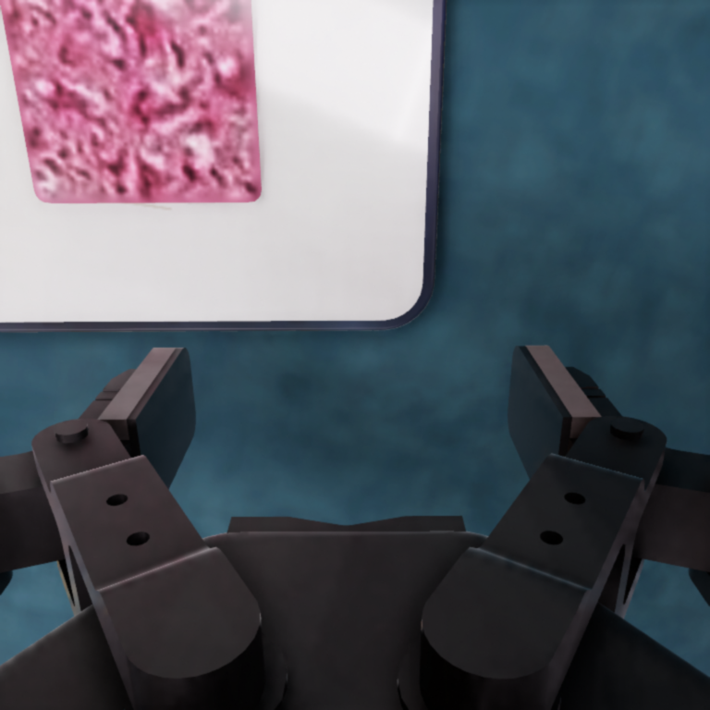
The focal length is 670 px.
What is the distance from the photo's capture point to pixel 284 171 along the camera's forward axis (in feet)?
0.551

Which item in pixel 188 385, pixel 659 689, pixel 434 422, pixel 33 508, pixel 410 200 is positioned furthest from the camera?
pixel 434 422

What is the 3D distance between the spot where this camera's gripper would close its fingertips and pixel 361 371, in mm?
41

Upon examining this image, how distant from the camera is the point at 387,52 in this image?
0.517ft

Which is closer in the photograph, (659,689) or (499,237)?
(659,689)

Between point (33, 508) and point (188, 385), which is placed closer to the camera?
point (33, 508)

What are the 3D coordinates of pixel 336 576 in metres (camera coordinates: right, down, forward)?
(-0.002, 0.026, 0.078)

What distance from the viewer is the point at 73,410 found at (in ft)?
0.658

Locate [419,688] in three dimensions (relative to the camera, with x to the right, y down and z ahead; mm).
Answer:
(6, 31, 62)

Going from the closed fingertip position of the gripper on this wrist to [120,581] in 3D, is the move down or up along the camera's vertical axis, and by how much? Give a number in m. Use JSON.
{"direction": "down", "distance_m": 0.016}

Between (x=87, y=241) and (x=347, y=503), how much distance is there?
0.109 metres

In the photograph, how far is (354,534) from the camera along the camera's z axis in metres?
0.085

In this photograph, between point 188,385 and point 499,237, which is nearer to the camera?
point 188,385

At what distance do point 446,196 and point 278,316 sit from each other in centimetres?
5.5

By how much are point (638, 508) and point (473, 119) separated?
0.373 ft

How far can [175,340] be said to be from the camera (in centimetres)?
19.2

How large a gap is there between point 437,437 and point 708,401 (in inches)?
3.17

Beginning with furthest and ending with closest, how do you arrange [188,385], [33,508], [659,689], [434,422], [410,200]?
[434,422]
[410,200]
[188,385]
[33,508]
[659,689]

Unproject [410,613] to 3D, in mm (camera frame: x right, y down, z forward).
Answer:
(6, 28, 72)

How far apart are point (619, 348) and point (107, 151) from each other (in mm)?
147

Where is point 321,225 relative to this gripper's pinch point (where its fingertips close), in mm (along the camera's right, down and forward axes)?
(-8, -40, 19)

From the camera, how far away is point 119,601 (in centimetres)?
6.3

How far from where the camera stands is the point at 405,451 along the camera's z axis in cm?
20.6

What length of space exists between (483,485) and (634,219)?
9.0 cm

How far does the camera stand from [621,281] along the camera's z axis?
0.608ft

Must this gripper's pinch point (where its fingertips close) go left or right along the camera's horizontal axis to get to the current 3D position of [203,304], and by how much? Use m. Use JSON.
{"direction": "left", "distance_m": 0.040}

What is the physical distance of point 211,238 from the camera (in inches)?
6.86
